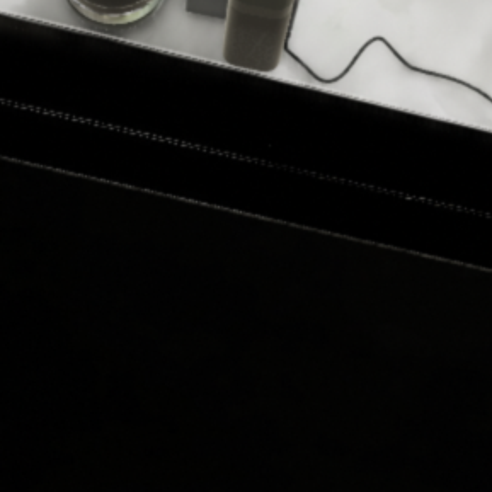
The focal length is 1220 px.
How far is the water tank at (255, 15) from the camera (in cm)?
177.3
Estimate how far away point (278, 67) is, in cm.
196.5
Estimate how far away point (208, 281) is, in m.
2.73
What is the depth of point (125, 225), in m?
2.75
